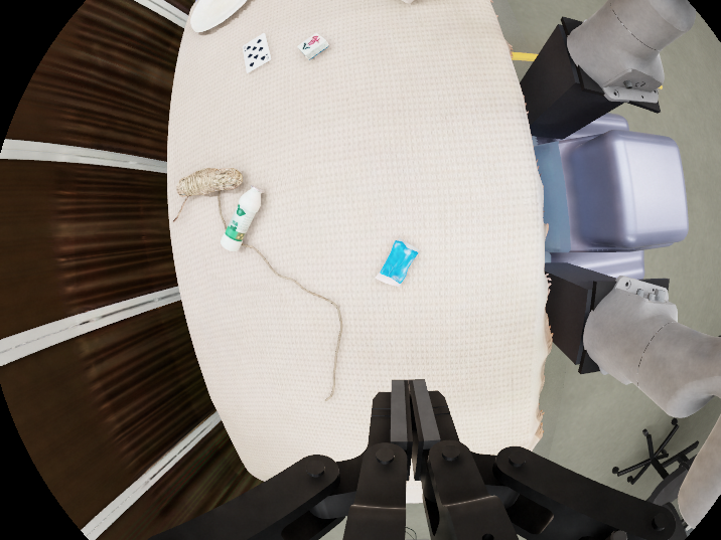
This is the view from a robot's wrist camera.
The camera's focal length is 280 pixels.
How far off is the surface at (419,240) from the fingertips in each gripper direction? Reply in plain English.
To bring the fingertips to the surface at (419,240), the gripper must move 1.5 inches to the right, 1.3 inches up and 12.4 inches forward.

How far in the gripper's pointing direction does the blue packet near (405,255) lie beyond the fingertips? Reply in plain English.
To be level with the blue packet near (405,255), the gripper must still advance 12.0 inches.

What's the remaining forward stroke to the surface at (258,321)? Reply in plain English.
The forward distance from the fingertips along the tool axis to the surface at (258,321) is 13.6 inches.

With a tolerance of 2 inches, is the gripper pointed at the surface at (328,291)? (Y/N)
N

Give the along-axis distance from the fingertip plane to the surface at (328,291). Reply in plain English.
The forward distance from the fingertips along the tool axis to the surface at (328,291) is 12.9 inches.

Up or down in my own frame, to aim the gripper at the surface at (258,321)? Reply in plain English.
To aim directly at the surface at (258,321), the end effector must shift, in its own frame, down.

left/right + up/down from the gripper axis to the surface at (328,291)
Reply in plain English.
The in-plane displacement from the gripper axis to the surface at (328,291) amounts to 4.0 inches to the left and 1.9 inches down.

